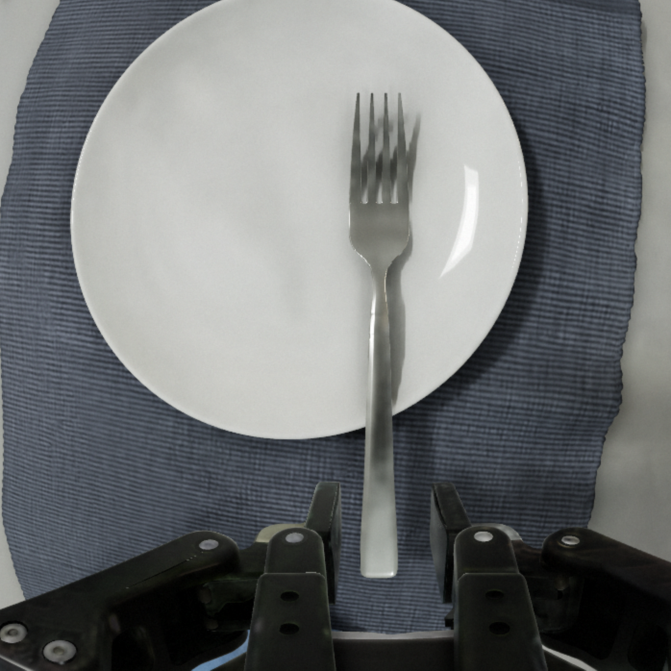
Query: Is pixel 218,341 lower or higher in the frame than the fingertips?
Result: higher
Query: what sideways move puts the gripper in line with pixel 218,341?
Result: left 7 cm
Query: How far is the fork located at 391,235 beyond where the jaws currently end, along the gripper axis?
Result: 6 cm
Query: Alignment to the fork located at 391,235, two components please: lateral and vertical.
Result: right 0 cm; up 9 cm
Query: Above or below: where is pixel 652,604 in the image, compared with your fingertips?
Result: below
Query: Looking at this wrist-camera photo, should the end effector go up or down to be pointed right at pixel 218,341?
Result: up
